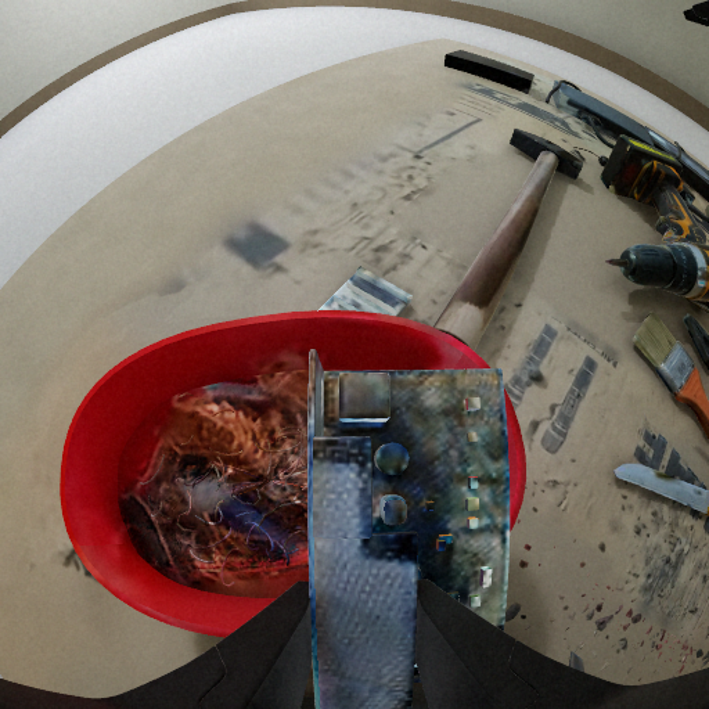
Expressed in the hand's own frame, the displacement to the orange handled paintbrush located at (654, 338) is 10.9 inches to the right, 3.2 inches up and 6.5 inches forward.
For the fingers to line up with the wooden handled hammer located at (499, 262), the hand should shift 4.7 inches to the right.
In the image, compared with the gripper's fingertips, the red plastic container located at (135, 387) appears higher.
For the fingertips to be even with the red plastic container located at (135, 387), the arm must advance 3.5 inches.
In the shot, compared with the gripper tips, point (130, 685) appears lower.
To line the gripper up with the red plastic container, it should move 4.7 inches to the left and 1.8 inches up.
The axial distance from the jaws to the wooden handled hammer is 7.3 inches.
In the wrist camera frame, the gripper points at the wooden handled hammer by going up.
